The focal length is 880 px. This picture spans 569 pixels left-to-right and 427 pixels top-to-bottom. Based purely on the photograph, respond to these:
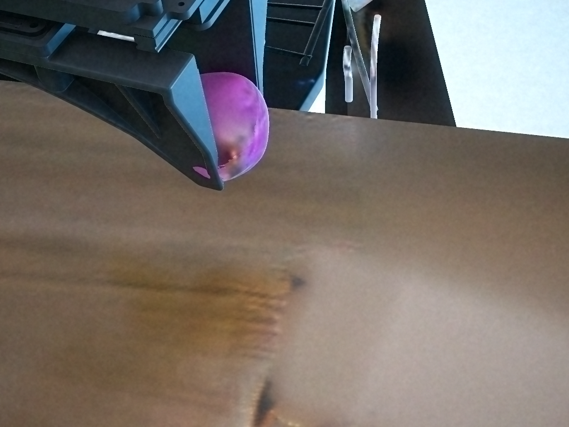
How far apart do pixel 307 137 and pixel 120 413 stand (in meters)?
0.203

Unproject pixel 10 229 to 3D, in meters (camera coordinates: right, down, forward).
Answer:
(-0.137, 0.008, 0.441)

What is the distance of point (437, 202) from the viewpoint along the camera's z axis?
0.453 meters

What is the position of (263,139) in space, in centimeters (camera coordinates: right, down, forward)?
(-0.9, -3.2, 38.4)

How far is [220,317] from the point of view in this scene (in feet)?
1.298

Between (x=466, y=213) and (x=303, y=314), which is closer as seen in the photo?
(x=303, y=314)

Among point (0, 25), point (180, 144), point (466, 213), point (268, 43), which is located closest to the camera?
point (0, 25)

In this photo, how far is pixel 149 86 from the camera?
12.52 inches

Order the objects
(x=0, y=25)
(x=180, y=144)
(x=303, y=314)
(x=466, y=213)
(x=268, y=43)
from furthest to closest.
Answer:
(x=268, y=43), (x=466, y=213), (x=303, y=314), (x=180, y=144), (x=0, y=25)

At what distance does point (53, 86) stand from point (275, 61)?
1.527ft

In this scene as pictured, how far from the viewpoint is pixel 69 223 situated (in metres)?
0.444

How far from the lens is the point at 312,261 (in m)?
0.422

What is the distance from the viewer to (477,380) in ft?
1.207

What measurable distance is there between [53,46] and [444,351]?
0.669 ft

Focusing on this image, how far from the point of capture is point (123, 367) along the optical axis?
0.375 meters

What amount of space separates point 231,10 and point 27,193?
0.162 m

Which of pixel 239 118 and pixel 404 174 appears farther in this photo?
pixel 404 174

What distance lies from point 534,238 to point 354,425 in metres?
0.144

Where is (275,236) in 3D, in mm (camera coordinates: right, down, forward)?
(-5, 11, 435)

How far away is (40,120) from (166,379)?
0.209 metres

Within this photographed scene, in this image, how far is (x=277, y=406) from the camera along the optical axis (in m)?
0.359

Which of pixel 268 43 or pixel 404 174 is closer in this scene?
pixel 404 174

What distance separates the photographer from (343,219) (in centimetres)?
44.4
